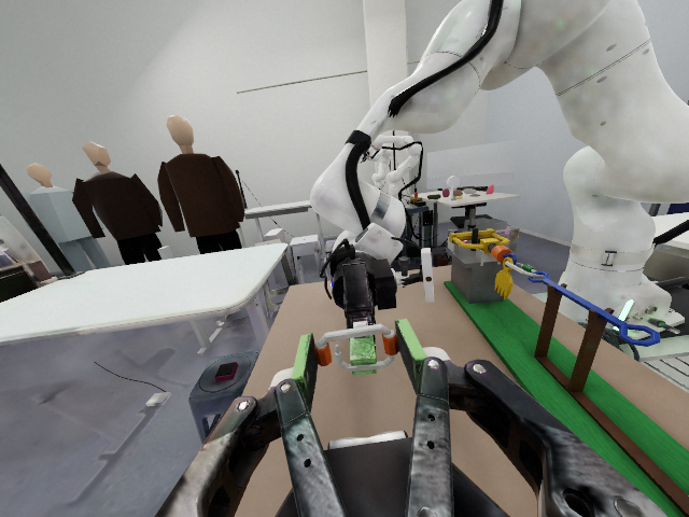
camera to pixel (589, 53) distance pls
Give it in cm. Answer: 34.9 centimetres or so.
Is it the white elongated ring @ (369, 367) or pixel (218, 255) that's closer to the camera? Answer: Looks like the white elongated ring @ (369, 367).
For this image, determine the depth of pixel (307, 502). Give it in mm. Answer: Approximately 63 millimetres.
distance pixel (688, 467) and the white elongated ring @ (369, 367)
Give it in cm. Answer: My estimate is 31.6 centimetres.
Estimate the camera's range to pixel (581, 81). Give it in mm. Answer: 371 millimetres or so.
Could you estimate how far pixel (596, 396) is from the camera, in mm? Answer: The depth is 273 millimetres.
